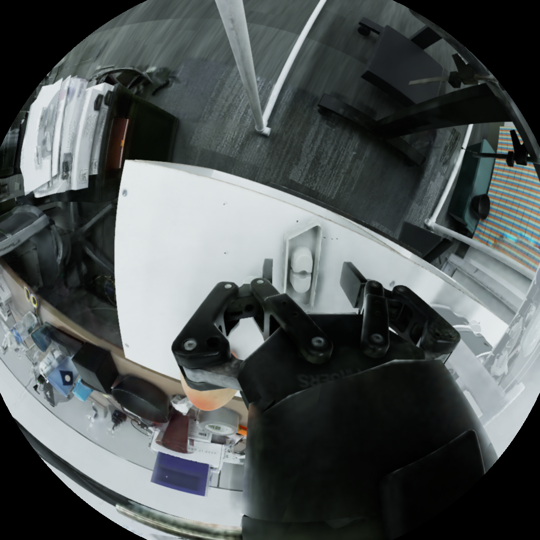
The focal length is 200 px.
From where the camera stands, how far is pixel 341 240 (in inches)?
7.12

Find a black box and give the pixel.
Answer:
[90,368]

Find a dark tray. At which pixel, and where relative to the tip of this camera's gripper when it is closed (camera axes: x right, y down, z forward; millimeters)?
(61,340), offset (-667, 218, 191)

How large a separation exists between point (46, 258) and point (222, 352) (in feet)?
3.84

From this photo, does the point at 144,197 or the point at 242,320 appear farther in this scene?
the point at 242,320

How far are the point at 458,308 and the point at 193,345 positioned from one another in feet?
1.20

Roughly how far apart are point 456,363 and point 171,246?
0.32 meters

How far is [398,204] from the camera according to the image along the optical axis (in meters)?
0.95

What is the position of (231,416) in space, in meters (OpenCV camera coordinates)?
(-0.099, 0.381, 0.431)

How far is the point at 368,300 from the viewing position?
0.10 meters

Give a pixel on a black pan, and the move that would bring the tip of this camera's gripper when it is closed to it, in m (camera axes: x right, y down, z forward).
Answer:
[127,389], offset (-0.373, 0.289, 0.176)

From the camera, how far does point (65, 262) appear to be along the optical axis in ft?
2.60

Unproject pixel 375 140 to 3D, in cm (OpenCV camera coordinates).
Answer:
(54.6, -67.4, 81.2)

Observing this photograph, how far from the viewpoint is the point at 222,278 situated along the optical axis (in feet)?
0.65

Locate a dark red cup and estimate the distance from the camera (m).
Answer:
(170,440), 0.339 m

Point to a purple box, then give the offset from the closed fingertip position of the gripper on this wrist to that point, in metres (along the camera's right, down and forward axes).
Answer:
(196,482), offset (-0.227, 0.571, 0.138)

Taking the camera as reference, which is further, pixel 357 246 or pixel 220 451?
pixel 220 451

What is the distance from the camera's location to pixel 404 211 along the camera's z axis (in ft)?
3.17

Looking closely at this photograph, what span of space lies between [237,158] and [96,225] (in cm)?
100.3

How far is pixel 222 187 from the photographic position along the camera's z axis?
16.1cm

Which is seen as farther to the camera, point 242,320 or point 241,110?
point 241,110

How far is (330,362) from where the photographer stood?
0.07 metres
